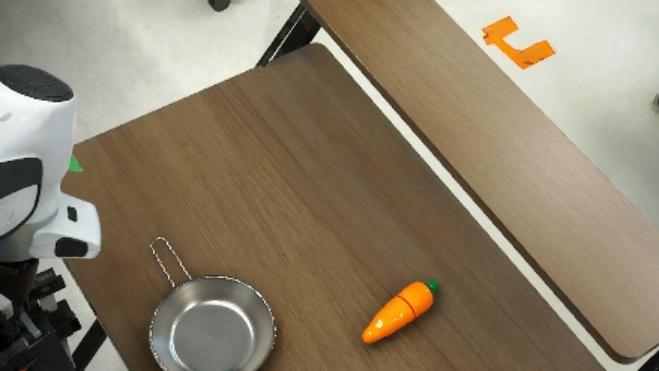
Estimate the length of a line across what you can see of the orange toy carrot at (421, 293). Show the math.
Physical size ≈ 3.2 cm
Opposite edges: (413, 283), (430, 305)
Apparent size = sqrt((430 - 413)^2 + (305 - 283)^2) = 28 px
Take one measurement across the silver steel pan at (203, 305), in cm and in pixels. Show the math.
Physical size ≈ 12.2 cm
Opposite edges: (157, 304), (268, 304)
Apparent size = 268 - 157 = 111 px
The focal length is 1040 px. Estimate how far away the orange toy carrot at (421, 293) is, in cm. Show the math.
Depth = focal length * physical size / apparent size = 1040 * 3.2 / 28 = 118.9 cm
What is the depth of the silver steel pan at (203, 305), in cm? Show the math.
Depth = focal length * physical size / apparent size = 1040 * 12.2 / 111 = 114.3 cm
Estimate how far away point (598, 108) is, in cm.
238.3
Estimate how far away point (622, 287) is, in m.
1.113
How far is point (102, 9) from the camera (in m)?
2.401
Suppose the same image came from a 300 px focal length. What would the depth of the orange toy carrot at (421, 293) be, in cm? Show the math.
Depth = focal length * physical size / apparent size = 300 * 3.2 / 28 = 34.3 cm
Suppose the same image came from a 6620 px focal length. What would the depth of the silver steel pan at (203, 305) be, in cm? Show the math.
Depth = focal length * physical size / apparent size = 6620 * 12.2 / 111 = 727.6 cm
